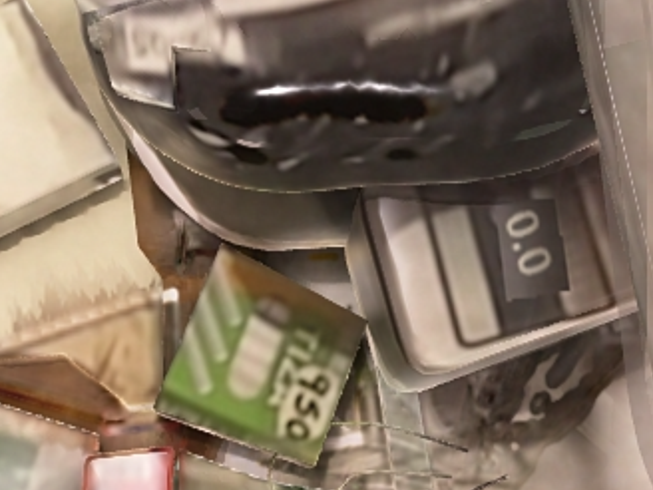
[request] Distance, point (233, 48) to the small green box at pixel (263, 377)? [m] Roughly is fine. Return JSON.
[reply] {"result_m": 0.14}
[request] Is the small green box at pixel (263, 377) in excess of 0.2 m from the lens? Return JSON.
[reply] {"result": true}
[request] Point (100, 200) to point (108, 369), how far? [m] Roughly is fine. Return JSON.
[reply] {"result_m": 0.07}
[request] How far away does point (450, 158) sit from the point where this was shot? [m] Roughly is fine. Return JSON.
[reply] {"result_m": 0.39}
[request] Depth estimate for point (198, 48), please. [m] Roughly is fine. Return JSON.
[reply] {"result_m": 0.39}
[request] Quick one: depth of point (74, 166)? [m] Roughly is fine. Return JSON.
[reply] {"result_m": 0.46}
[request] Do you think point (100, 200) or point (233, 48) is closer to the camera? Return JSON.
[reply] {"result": "point (233, 48)"}
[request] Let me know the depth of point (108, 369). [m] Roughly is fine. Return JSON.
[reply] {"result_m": 0.47}
